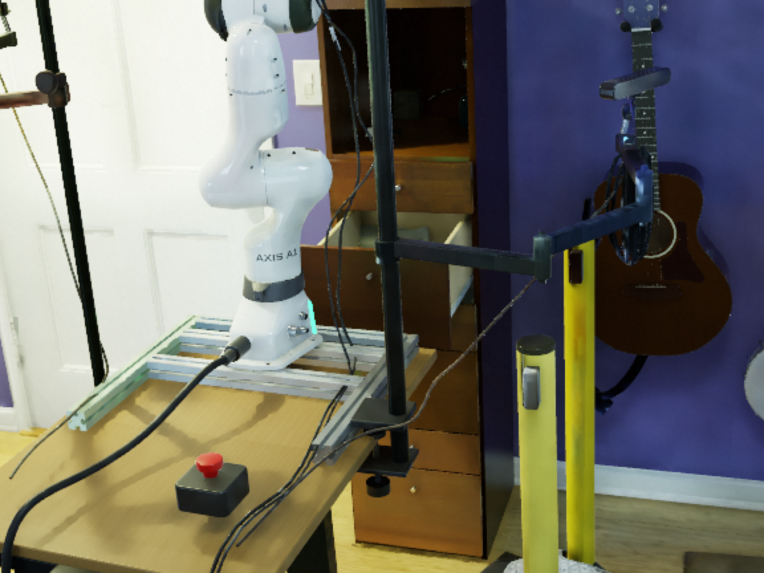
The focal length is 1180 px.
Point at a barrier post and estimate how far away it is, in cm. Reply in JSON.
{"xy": [584, 390], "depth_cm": 252.7}
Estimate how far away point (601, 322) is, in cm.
302.1
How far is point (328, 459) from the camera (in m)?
1.97
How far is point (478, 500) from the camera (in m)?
3.04
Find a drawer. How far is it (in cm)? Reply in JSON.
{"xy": [415, 181], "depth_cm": 277.4}
